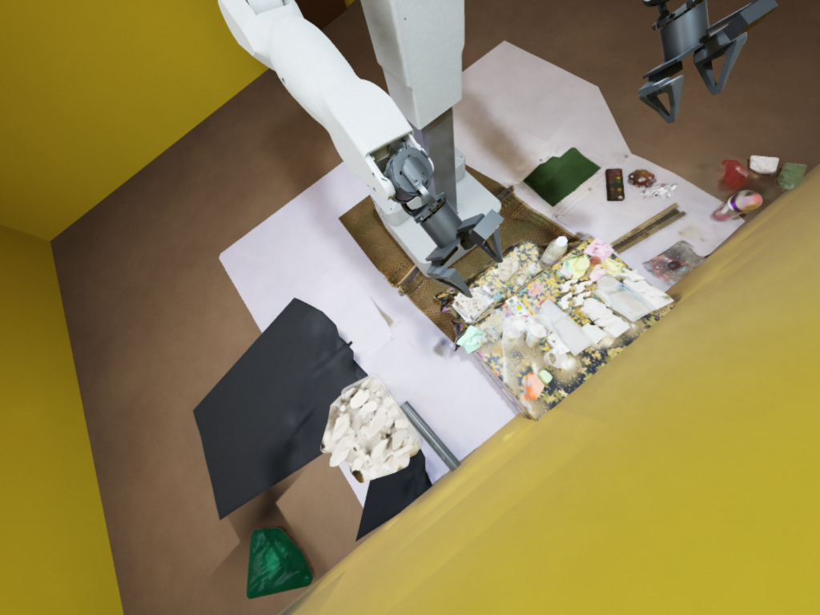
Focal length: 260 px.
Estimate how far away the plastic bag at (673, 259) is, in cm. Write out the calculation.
Actual size ≈ 14.8 cm
Edge pixels: (667, 249), (684, 276)
Apparent size = √((684 - 667)² + (276 - 249)²) = 32 px
Depth = focal length × actual size / apparent size = 260 × 14.8 / 32 = 120.2 cm
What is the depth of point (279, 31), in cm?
39.9
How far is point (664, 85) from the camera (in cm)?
46.6
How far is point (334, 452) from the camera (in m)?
1.06
